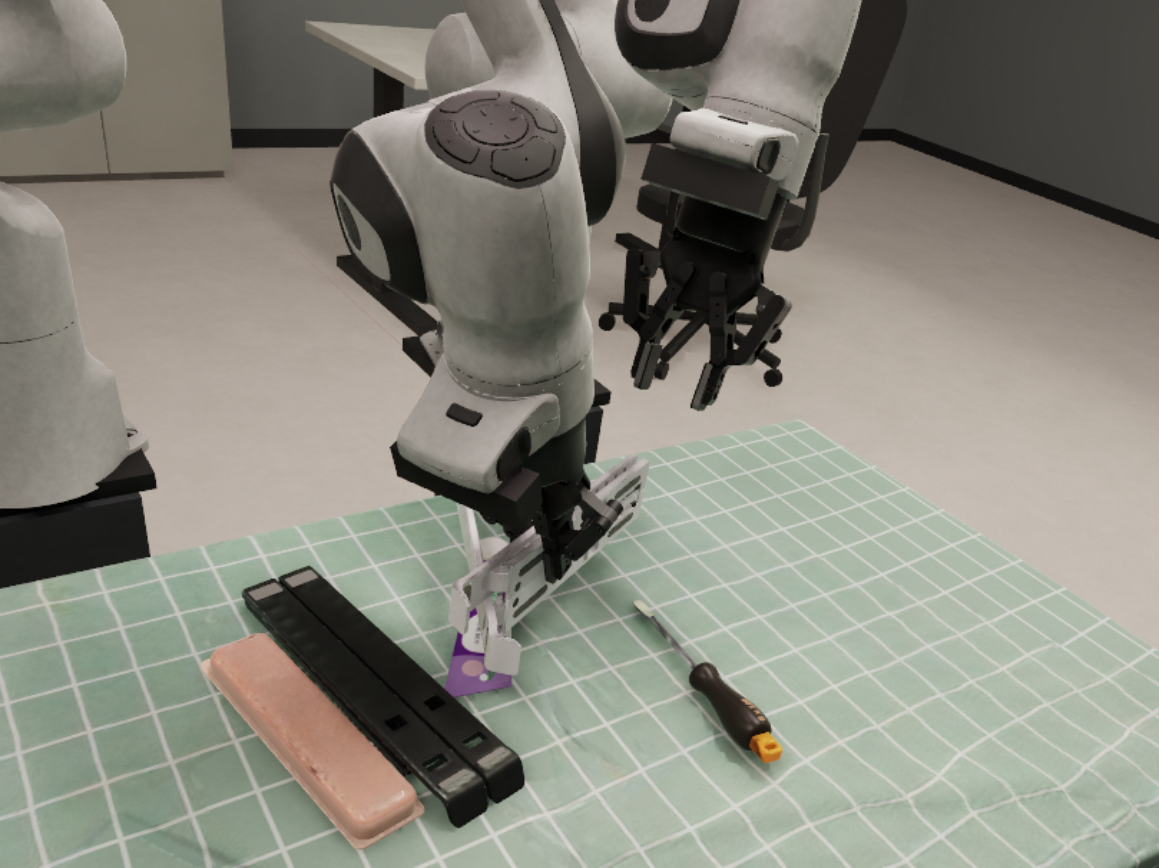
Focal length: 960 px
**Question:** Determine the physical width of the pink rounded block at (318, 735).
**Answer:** 4.6 centimetres

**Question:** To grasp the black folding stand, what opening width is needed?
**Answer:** 6.3 centimetres

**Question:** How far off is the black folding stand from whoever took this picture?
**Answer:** 66.0 centimetres

